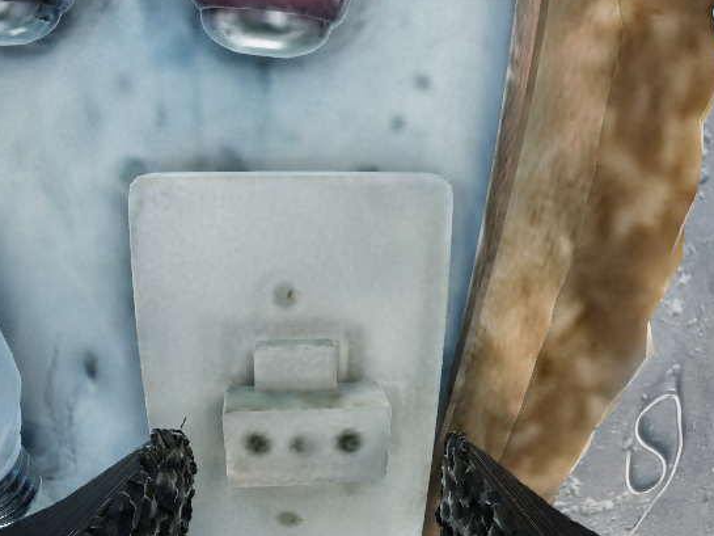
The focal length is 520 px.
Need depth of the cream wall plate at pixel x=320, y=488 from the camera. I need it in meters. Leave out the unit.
0.120
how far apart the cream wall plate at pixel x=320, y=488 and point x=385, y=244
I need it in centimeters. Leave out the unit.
6.2
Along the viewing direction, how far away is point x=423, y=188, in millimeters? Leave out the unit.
106
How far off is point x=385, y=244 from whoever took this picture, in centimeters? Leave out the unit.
10.8
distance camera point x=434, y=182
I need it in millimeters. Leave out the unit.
107
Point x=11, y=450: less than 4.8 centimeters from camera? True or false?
false
